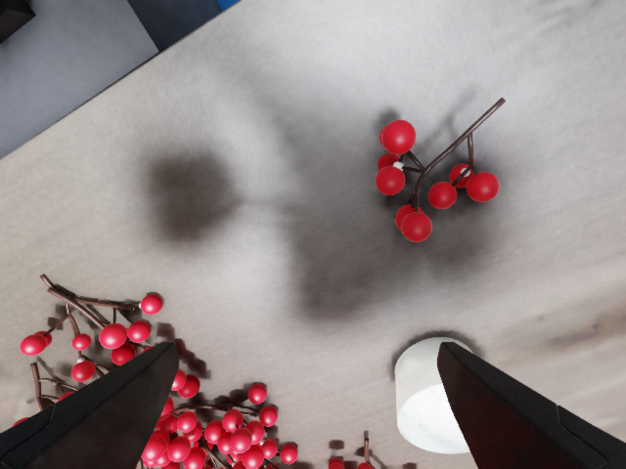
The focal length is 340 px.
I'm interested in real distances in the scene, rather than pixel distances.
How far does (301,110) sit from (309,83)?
1.3 centimetres

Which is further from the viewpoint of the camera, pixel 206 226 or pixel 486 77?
pixel 206 226

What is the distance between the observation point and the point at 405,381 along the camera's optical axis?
8.02 inches

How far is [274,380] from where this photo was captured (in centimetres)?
23.8

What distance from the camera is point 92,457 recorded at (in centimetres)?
7.4

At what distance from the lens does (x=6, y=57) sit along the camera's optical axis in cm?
16.2

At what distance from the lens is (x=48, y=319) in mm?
221

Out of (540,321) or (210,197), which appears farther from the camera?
(540,321)

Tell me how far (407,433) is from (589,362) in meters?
0.132

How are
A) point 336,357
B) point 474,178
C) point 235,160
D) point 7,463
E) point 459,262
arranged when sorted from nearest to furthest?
point 7,463
point 474,178
point 235,160
point 459,262
point 336,357

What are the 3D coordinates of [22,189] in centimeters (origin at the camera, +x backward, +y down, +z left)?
(-18.4, -2.5, 15.8)

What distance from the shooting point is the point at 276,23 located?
15.0cm

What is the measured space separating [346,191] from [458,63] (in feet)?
0.255

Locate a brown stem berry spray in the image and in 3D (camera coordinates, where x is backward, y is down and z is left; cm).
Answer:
(485,187), at (-14.7, -2.0, -7.4)

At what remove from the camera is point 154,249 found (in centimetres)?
19.7

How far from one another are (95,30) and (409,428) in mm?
272

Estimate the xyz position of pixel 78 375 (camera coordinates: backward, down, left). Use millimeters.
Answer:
(-202, 84, 139)

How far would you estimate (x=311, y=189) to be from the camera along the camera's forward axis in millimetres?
180
